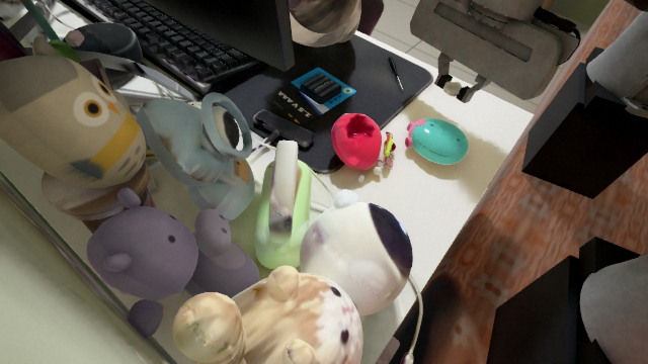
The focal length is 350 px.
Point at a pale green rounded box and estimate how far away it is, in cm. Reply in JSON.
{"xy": [274, 207], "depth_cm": 29.7}
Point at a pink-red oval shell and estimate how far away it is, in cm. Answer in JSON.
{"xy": [353, 151], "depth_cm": 42.5}
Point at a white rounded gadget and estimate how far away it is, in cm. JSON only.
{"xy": [341, 238], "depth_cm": 28.7}
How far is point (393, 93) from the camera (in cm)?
55.7
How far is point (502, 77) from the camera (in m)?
0.441
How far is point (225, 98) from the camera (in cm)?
34.9
